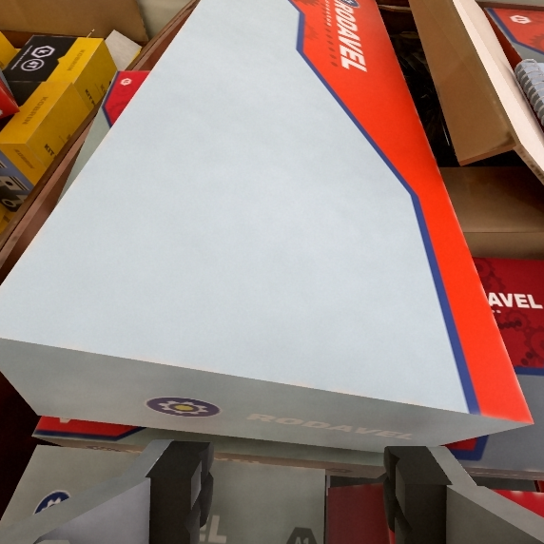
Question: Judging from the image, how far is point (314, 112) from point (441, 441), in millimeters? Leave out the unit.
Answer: 130

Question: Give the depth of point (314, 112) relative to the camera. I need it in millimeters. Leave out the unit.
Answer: 135

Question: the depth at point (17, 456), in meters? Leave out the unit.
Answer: 0.154

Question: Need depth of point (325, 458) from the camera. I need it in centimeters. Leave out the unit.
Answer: 12.9

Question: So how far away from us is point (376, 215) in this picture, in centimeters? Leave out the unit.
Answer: 11.0

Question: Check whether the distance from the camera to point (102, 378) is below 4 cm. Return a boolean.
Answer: False

